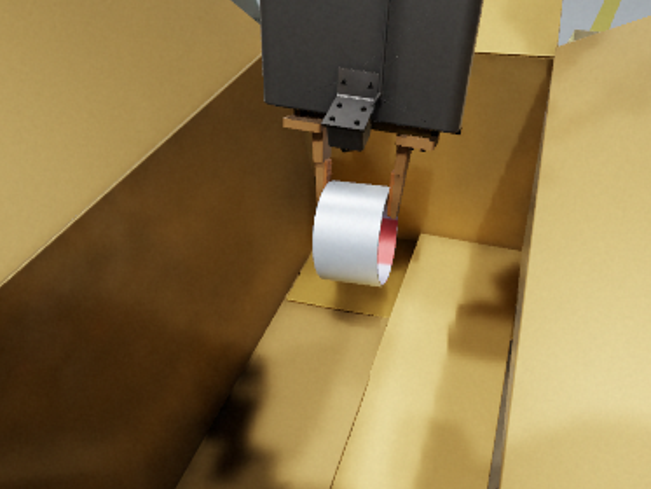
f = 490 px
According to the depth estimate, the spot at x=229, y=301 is 0.509m from the camera.
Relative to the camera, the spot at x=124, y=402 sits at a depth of 0.395m.
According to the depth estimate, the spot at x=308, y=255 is 0.667m from the camera.
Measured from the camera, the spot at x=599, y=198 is 0.260m away.
